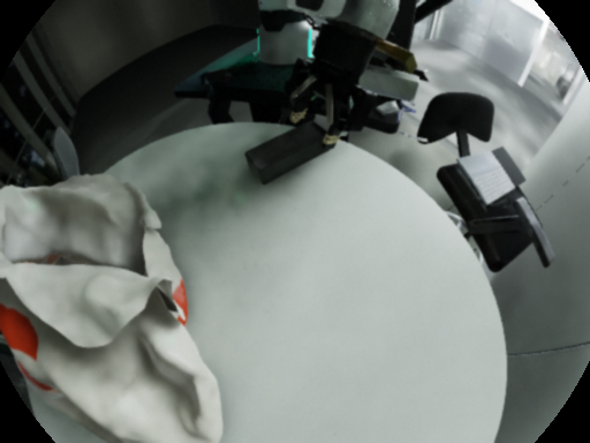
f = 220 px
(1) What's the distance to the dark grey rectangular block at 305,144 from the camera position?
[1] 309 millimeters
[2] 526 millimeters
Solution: 1
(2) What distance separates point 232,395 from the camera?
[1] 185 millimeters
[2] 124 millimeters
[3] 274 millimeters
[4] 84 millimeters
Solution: 1
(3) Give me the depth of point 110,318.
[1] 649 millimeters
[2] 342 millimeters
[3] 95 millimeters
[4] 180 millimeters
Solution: 3
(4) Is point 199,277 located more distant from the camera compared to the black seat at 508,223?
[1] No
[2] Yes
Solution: 1
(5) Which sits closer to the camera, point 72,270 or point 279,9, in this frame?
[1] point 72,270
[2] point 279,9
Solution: 1
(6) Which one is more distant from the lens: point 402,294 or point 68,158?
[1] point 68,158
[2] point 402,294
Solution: 1
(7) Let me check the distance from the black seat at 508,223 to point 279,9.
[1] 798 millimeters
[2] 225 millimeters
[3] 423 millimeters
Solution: 1
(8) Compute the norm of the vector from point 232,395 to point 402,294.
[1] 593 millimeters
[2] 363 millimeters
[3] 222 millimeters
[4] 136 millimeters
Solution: 3
